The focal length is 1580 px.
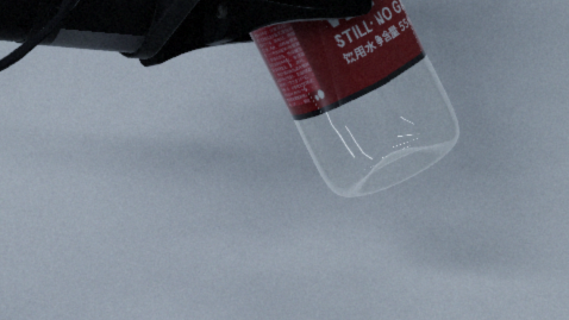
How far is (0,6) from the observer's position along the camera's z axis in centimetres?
56.9

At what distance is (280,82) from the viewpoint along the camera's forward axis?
0.645 m

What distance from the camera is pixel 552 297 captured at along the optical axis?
0.704 meters

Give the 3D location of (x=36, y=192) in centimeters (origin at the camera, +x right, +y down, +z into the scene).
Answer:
(-12.2, 1.6, 77.7)

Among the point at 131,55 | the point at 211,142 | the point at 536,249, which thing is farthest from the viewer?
the point at 211,142

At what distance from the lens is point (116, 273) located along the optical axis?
29.53 inches

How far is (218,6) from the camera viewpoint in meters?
0.583

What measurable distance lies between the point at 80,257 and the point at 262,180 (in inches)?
3.75

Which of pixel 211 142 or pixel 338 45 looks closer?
pixel 338 45

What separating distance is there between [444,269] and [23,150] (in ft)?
0.728

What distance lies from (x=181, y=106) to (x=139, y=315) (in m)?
0.110

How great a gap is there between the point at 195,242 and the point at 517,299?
0.503 ft

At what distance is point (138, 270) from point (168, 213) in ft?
0.104

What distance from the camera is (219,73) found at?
2.580 ft

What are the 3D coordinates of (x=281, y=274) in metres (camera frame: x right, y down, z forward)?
(-0.001, 0.053, 0.734)

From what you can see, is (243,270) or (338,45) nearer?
(338,45)

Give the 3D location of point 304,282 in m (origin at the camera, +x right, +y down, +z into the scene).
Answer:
(0.009, 0.057, 0.730)

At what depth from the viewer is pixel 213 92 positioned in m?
0.782

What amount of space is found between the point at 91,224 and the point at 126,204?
0.065 ft

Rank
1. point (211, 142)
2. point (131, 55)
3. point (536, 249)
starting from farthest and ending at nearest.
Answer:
point (211, 142) → point (536, 249) → point (131, 55)

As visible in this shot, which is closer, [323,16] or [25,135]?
[323,16]

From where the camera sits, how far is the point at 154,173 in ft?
2.524

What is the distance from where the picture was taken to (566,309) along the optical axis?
0.701 m
